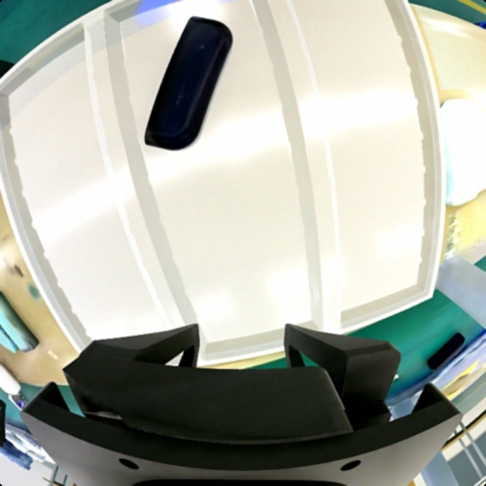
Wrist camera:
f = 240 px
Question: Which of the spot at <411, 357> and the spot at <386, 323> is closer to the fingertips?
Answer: The spot at <386, 323>

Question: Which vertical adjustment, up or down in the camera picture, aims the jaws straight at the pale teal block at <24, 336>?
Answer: Down

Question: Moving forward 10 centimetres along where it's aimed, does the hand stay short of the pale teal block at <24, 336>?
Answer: Nope

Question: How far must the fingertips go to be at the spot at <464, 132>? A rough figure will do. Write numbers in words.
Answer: Twenty-five centimetres

